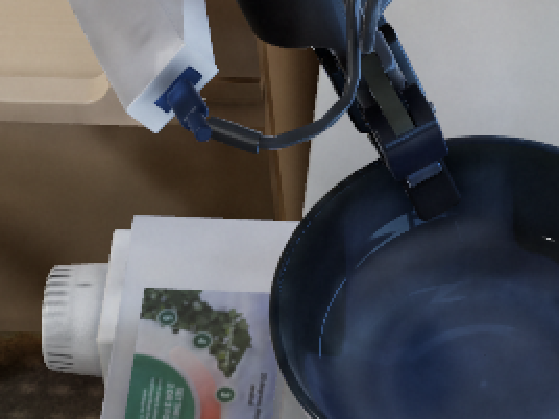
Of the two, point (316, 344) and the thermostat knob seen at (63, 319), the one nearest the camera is point (316, 344).
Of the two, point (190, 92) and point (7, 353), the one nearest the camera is point (190, 92).
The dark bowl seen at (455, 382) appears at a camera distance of 1.33 m.
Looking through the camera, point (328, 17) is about 1.25 m away.
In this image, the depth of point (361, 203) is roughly 1.34 m.
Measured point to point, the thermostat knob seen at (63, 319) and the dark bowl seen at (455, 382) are 0.34 m apart.
